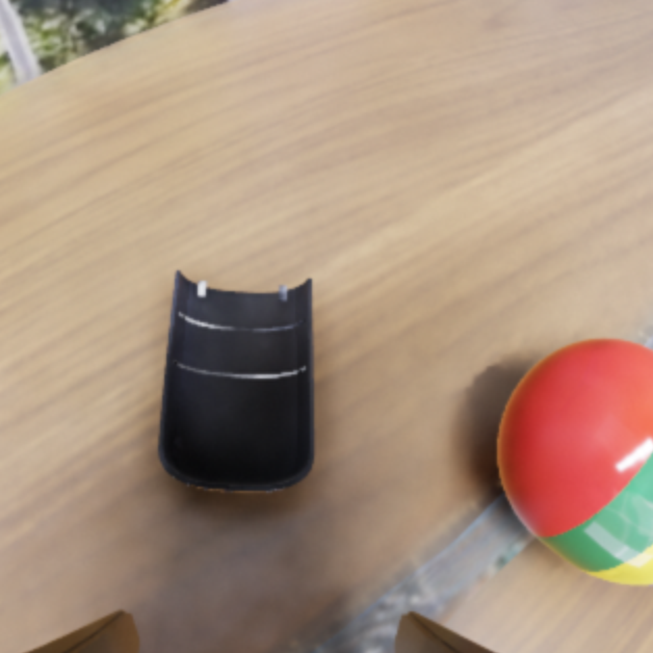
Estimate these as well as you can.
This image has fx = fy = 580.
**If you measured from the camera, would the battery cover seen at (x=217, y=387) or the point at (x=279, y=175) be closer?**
the battery cover seen at (x=217, y=387)

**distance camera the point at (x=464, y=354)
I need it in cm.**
~18.0 centimetres

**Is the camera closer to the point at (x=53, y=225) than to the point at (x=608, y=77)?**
yes

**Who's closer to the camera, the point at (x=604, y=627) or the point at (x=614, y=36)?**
the point at (x=604, y=627)

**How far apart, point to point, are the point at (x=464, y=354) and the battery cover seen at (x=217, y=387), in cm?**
~7.8 centimetres

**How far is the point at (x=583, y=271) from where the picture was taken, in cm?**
~20.4 centimetres

